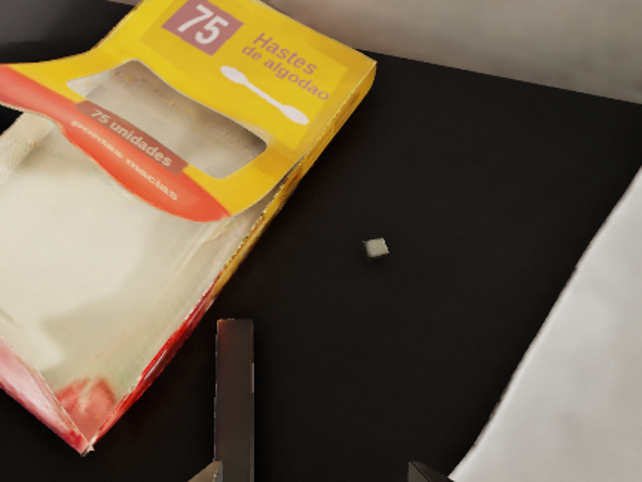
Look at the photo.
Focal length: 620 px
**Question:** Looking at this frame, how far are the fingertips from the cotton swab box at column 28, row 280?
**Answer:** 12.1 cm

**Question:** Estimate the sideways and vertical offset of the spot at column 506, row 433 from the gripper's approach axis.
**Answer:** right 4.9 cm, then down 1.2 cm

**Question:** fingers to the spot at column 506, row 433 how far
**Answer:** 7.0 cm

